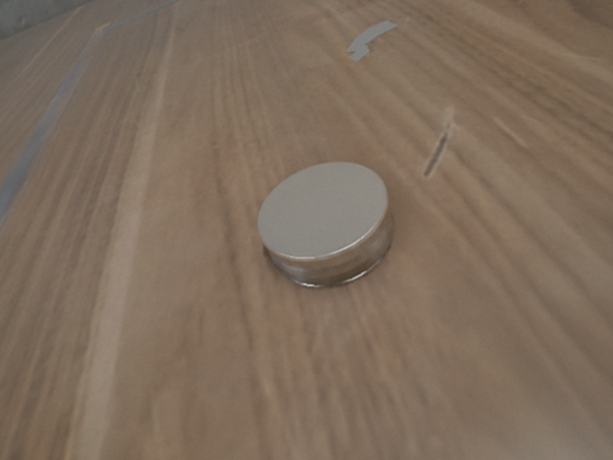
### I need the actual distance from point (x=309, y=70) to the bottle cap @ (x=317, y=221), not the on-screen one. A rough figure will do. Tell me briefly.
Just about 12 cm.

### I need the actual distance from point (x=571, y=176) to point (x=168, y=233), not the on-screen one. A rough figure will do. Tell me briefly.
Just about 13 cm.

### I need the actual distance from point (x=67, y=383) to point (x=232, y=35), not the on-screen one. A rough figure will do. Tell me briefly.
Just about 24 cm.

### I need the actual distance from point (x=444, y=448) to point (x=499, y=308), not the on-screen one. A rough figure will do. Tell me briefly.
Just about 3 cm.

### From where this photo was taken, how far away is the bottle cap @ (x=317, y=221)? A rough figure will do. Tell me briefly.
Estimated at 10 cm.

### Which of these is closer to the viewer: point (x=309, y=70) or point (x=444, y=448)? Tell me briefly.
Point (x=444, y=448), I think.

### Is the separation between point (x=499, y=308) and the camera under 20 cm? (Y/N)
Y

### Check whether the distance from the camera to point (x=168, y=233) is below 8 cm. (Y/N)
N

